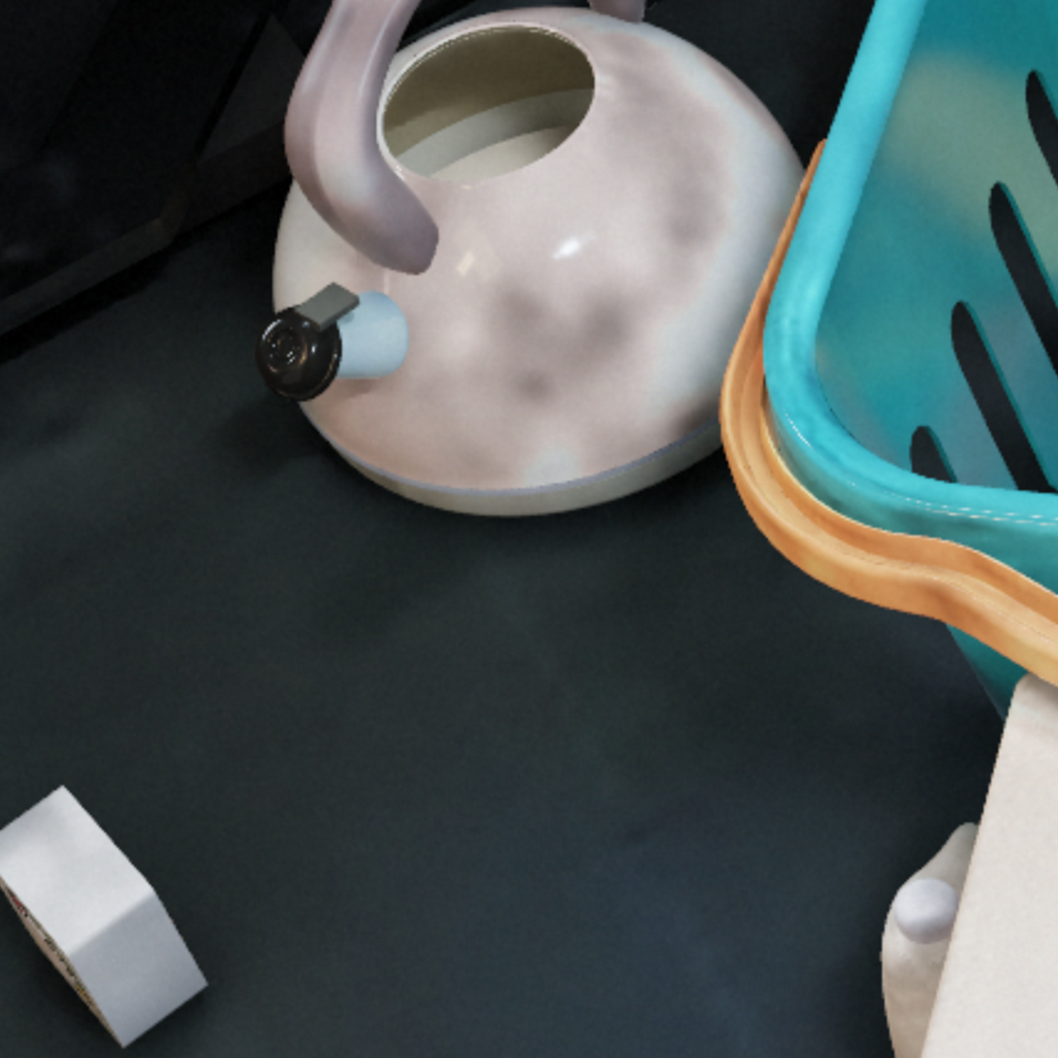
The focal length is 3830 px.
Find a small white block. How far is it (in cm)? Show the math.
Location: (130, 957)
Edge pixels: (19, 816), (168, 1013)
Size in pixels = √((168 − 19)² + (1013 − 816)²) = 247 px
True size ≈ 5.0 cm
Depth = focal length × true size / size in pixels = 3830 × 5.0 / 247 = 77.5 cm
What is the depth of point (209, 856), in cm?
80.0
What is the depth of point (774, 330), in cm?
68.1
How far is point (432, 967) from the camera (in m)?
0.771
